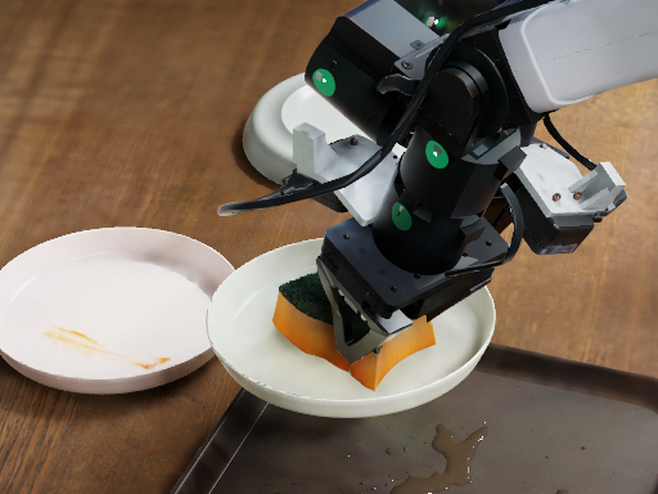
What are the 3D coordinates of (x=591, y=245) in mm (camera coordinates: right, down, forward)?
(195, -1, 1714)

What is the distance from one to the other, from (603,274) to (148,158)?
15.06 inches

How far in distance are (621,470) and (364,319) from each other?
8.73 inches

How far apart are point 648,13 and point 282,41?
846mm

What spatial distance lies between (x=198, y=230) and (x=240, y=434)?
25.6 cm

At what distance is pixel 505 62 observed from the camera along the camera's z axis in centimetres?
122.5

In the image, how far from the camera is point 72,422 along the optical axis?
5.081 feet

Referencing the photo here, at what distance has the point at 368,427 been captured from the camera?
5.032 feet

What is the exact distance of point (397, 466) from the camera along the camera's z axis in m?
1.500

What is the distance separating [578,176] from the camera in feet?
4.792

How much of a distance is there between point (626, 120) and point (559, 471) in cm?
45.4

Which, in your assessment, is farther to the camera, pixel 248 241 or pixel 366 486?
pixel 248 241

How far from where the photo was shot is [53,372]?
1588 mm

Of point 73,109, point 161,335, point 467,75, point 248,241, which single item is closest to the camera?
point 467,75

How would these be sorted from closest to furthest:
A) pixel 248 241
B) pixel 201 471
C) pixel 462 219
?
pixel 462 219 < pixel 201 471 < pixel 248 241

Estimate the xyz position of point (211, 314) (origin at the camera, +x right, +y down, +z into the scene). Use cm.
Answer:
(-7.5, 4.3, 147.6)

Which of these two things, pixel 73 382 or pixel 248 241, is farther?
pixel 248 241

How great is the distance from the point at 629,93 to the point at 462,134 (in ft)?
2.206

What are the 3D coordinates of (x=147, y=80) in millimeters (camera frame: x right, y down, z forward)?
(-152, -139, 1929)

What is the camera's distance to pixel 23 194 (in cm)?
178.5

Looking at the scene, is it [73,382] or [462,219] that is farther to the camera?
[73,382]

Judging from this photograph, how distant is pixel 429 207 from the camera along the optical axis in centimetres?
132.7

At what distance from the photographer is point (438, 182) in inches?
51.61
